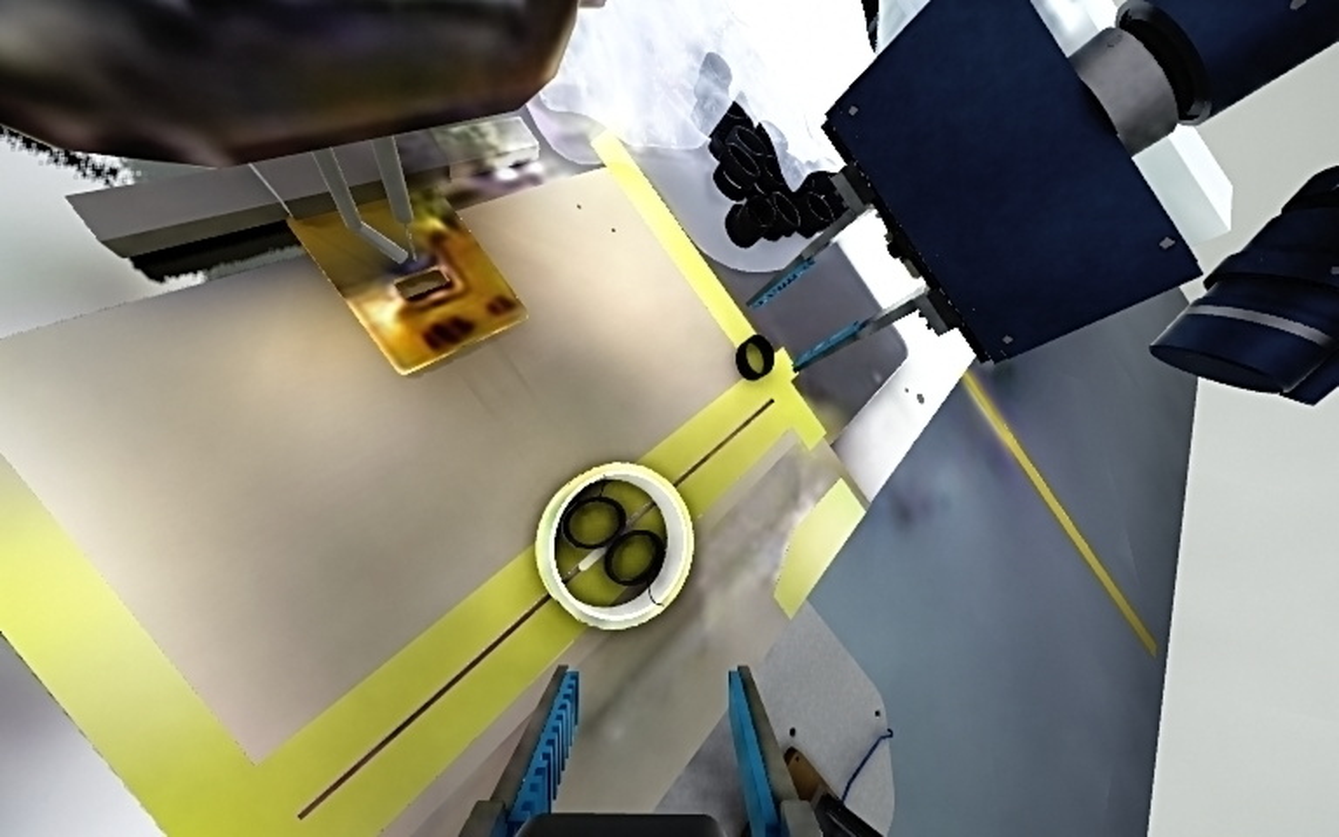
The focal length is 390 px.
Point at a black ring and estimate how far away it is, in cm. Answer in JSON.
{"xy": [619, 541], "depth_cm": 22.3}
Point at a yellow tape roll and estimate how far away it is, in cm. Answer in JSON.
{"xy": [680, 548], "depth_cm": 22.9}
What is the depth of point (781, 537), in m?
0.28
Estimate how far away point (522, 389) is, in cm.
23.6
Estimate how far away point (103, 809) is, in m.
0.14
